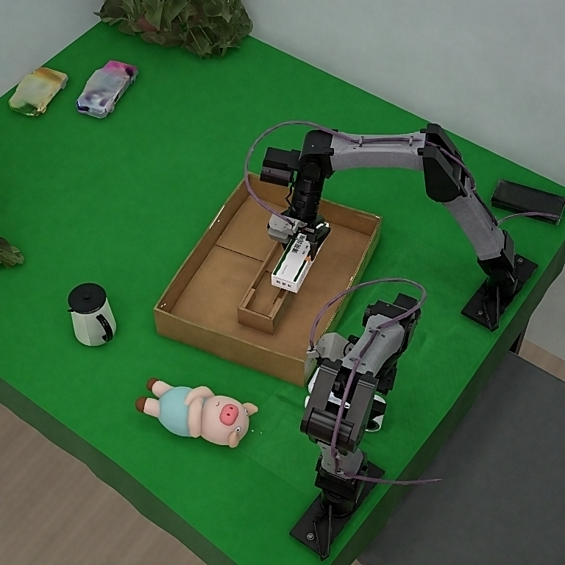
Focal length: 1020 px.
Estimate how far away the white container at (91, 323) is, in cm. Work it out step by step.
True span ≈ 8.4 cm
Edges: (74, 329), (113, 316)
Apparent span = √((113 − 74)² + (329 − 316)²) = 41 px
Depth = focal length × true span / apparent span = 1020 × 8.4 / 41 = 209.0 cm
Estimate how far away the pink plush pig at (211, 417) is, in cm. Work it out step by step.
True span ≈ 18.3 cm
Edges: (159, 398), (247, 431)
Apparent span = √((247 − 159)² + (431 − 398)²) = 94 px
Depth = focal length × true span / apparent span = 1020 × 18.3 / 94 = 198.6 cm
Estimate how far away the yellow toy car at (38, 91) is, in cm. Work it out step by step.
True span ≈ 9.0 cm
Edges: (23, 79), (50, 101)
Apparent span = √((50 − 23)² + (101 − 79)²) = 35 px
Depth = focal length × true span / apparent span = 1020 × 9.0 / 35 = 262.3 cm
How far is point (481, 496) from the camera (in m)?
2.200
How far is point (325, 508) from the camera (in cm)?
189.7
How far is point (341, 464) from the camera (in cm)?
172.2
